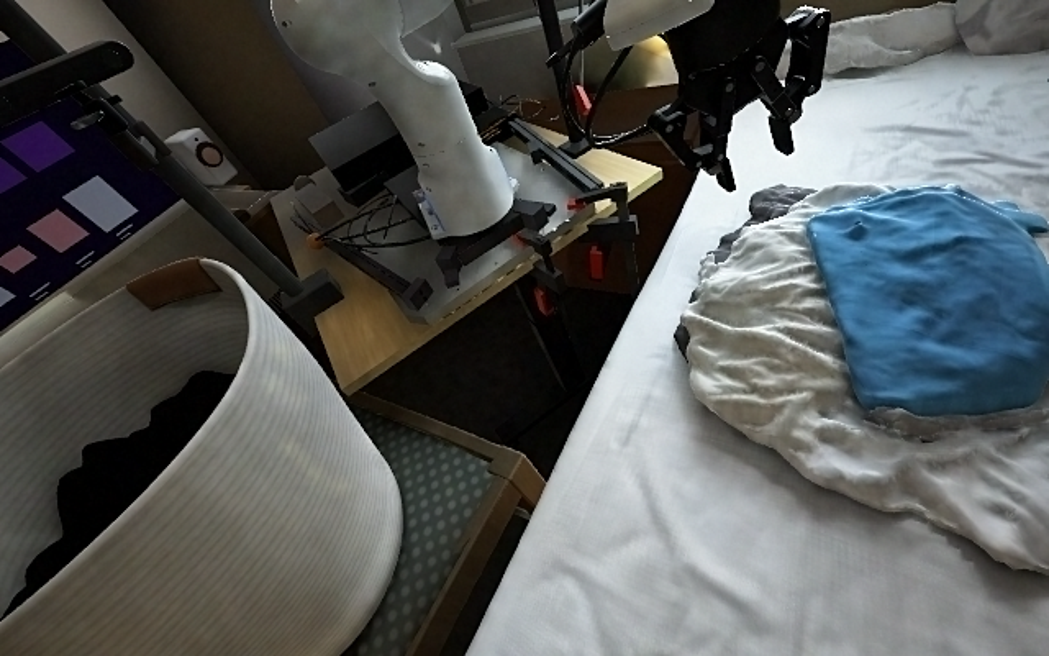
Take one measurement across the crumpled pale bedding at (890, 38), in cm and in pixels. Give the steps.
Actual span ≈ 11.3 cm
Edges: (887, 11), (894, 65)
Apparent span = √((894 − 887)² + (65 − 11)²) = 54 px
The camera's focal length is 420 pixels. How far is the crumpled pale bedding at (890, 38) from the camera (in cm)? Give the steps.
Distance from the camera = focal length × actual span / apparent span = 420 × 11.3 / 54 = 87.9 cm
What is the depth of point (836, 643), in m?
0.37
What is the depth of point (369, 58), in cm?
51.7
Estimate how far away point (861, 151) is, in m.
0.76
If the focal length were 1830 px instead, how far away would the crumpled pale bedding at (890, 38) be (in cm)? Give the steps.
Distance from the camera = focal length × actual span / apparent span = 1830 × 11.3 / 54 = 382.9 cm
